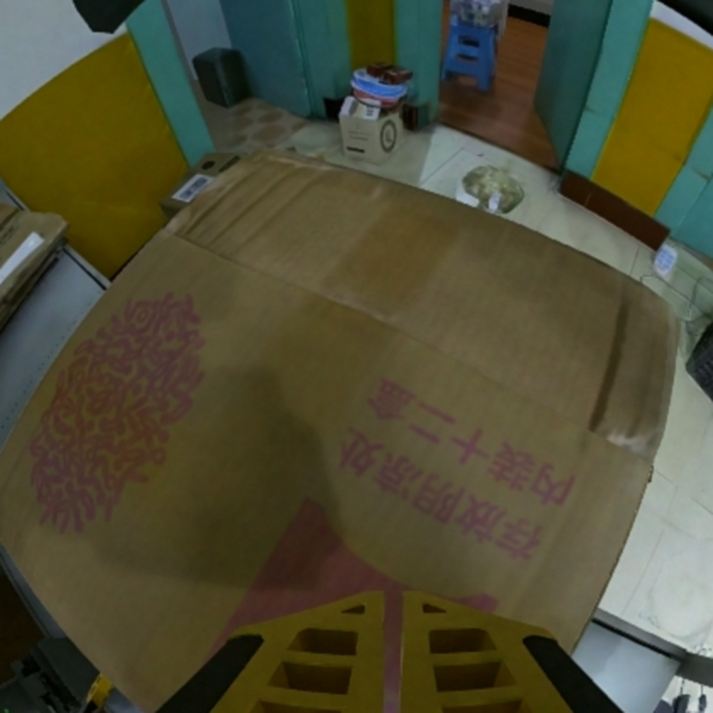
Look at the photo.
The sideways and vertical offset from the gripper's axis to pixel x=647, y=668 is ten inches right and ten inches down.
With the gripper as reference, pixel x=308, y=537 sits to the left.
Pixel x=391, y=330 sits four inches from the gripper's fingertips.
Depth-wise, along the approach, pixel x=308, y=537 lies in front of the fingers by two inches.
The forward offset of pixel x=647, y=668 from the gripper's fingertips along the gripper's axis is five inches.
